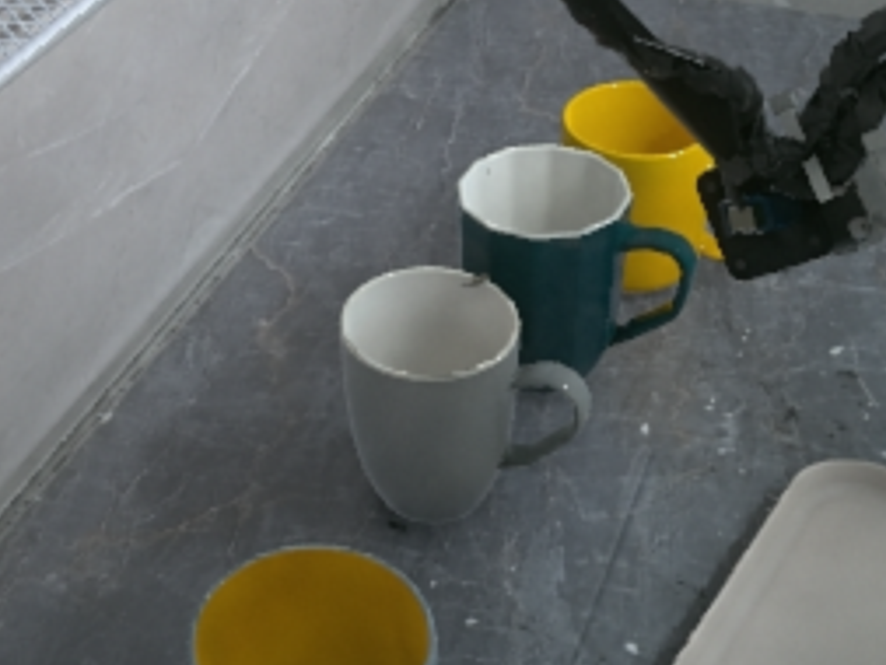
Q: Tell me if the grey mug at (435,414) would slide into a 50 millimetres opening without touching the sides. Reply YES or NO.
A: NO
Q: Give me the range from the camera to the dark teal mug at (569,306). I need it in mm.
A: 720 millimetres
